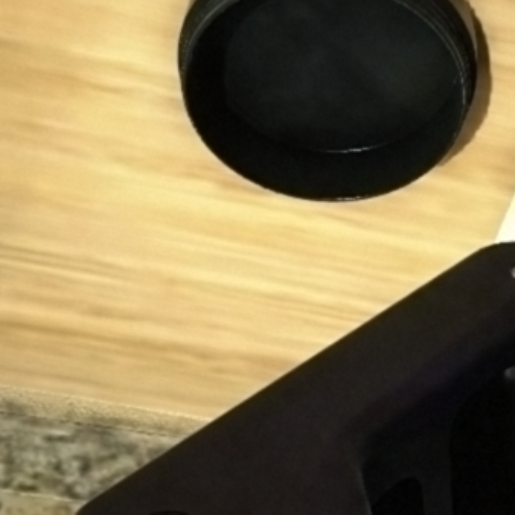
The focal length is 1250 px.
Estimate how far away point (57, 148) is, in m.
0.446
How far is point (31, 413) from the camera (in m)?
0.603
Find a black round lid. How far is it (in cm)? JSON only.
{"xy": [302, 99], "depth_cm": 42.7}
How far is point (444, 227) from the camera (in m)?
0.472
